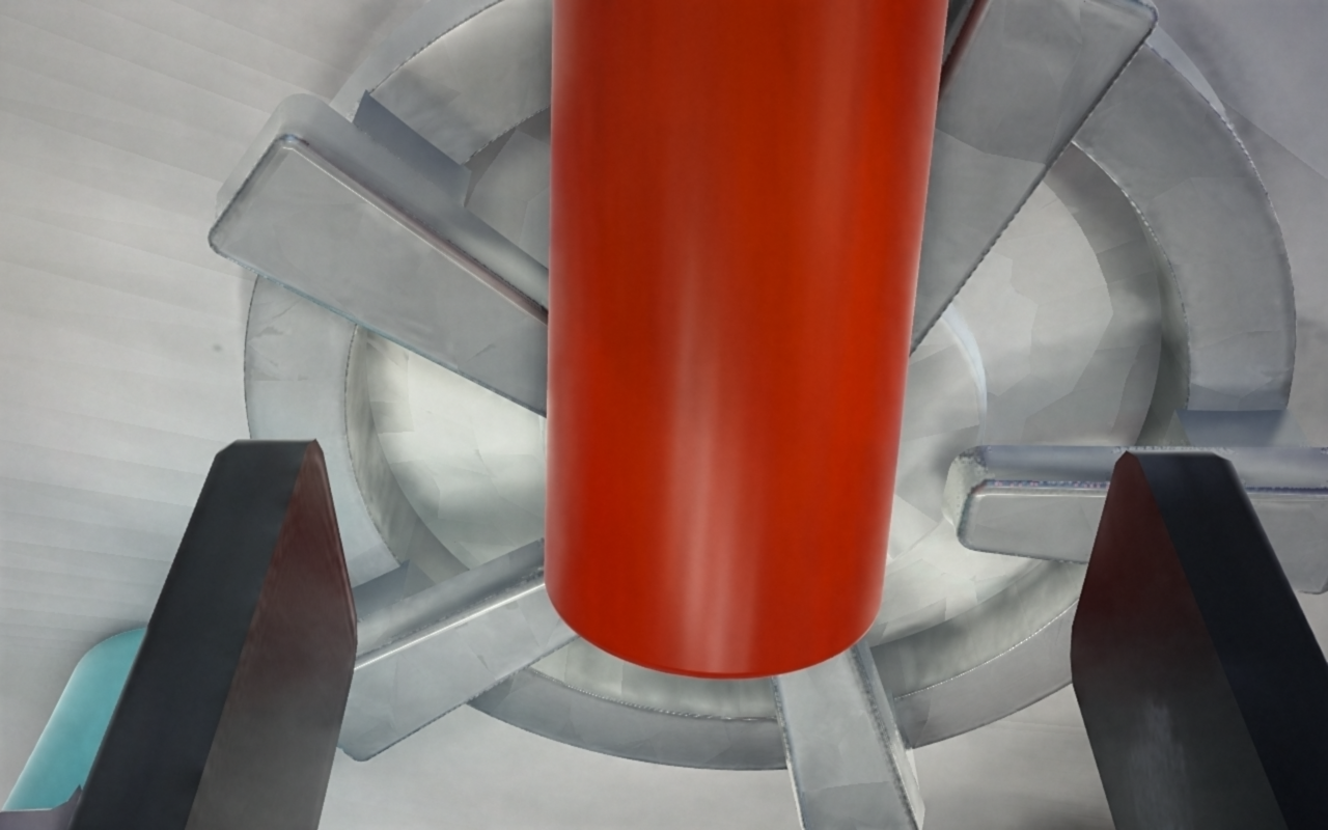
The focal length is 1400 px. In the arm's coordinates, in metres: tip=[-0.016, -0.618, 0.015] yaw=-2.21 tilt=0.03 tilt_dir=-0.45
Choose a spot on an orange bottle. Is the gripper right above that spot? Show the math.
Orange bottle: pixel (774, 164)
Going straight down, the gripper lands at: (714, 333)
Error right in the picture ≈ 0.005 m
Error up in the picture ≈ 0.014 m
Picture right, in the arm's axes = (cos(yaw), sin(yaw)) = (cos(-2.21), sin(-2.21)) = (-0.597, -0.803)
Picture up, in the arm's axes = (-sin(yaw), cos(yaw)) = (0.803, -0.597)
Move = error right * picture right + error up * picture up = 0.005 * (-0.597, -0.803) + 0.014 * (0.803, -0.597) = (0.008, -0.012) m
New position = tip + move = (-0.016, -0.618) + (0.008, -0.012) = (-0.008, -0.630) m
Length of the move = sqrt(0.008^2 + (-0.012)^2) = 0.014 m
Lined up (within 0.02 m)? 0.014 < 0.02, so yes
